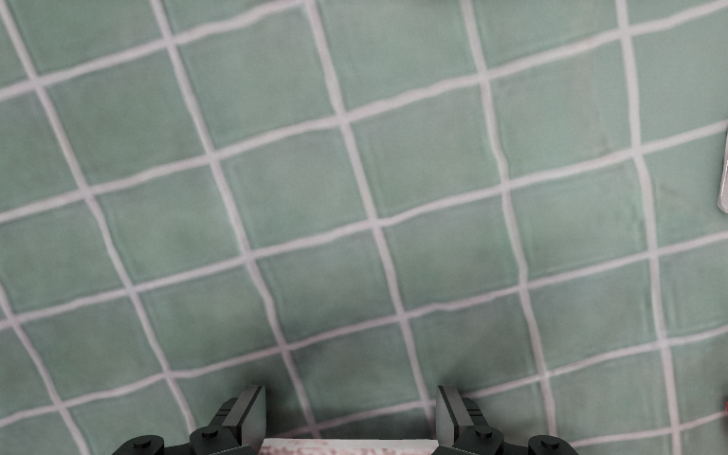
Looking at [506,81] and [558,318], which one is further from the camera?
[558,318]

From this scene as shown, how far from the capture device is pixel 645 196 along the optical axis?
173mm

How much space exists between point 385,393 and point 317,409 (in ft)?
0.095

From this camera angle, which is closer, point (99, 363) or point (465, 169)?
point (465, 169)

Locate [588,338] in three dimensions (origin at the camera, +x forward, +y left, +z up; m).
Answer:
(0.190, -0.087, -0.043)

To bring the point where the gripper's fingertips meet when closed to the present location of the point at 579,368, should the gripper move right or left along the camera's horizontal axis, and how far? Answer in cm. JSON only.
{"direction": "right", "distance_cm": 9.0}

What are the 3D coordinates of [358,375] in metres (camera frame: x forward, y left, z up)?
(0.196, 0.002, -0.059)

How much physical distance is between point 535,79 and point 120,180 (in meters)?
0.146

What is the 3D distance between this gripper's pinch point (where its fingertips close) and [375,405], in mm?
11

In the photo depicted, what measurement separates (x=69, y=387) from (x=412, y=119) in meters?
0.171

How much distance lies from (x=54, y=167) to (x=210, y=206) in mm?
55

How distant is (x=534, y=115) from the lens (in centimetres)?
16.5

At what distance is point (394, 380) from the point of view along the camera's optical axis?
19.6 centimetres

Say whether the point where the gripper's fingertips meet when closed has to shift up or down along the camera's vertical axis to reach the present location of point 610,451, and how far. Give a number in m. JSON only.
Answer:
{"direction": "down", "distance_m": 0.022}

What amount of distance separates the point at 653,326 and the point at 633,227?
43 millimetres

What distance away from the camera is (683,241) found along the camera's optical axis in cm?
17.8

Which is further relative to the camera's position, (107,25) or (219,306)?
(219,306)

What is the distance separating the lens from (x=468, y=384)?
0.193 m

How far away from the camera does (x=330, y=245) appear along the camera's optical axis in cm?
18.0

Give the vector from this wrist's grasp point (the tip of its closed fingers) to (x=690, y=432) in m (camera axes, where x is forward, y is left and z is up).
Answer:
(0.004, -0.138, -0.011)

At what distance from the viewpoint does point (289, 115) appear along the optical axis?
166mm

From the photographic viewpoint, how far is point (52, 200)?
0.575ft

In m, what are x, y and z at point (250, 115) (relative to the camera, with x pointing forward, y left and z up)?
(0.166, 0.038, 0.038)

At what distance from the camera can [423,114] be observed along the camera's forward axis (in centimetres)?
16.5

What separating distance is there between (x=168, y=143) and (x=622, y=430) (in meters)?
0.209
